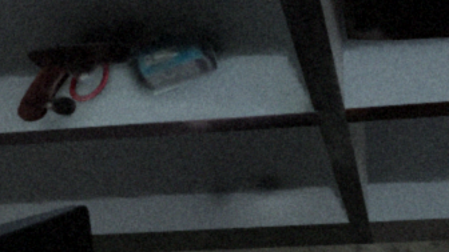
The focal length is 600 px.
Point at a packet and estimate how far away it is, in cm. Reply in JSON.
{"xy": [193, 55], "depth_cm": 53.4}
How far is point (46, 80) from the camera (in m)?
0.56
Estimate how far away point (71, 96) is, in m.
0.55
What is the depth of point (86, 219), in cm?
10.4
